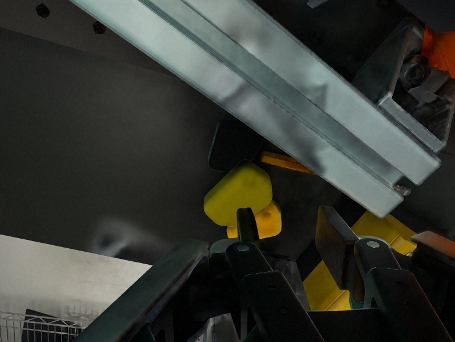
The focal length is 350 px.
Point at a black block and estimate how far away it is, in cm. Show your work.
Position in the image: (241, 147)
Edges: (212, 141), (256, 154)
Size in the image = √((256 - 212)² + (154 - 141)²) = 46 px
True size ≈ 2.6 cm
Distance from the camera = focal length × true size / size in the image = 350 × 2.6 / 46 = 19.8 cm
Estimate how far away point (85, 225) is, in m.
0.232
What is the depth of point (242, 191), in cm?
20.6
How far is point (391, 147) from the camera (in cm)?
15.8
